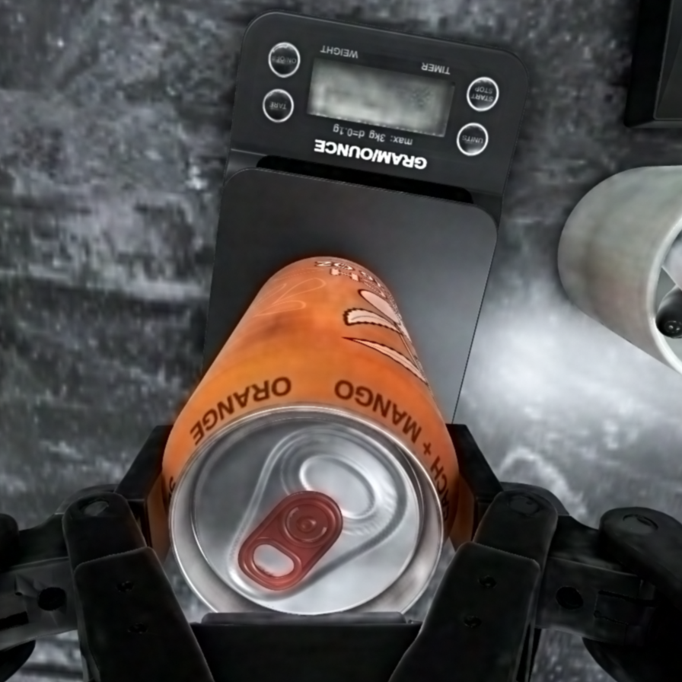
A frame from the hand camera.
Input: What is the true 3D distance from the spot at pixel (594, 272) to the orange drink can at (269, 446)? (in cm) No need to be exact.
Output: Approx. 19cm
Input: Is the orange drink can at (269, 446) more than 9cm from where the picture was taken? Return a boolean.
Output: True
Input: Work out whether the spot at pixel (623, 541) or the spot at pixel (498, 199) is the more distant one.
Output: The spot at pixel (498, 199)
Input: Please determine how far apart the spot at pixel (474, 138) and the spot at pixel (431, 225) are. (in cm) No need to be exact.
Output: Approx. 4cm
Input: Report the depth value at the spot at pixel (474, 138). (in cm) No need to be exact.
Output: Approx. 27cm
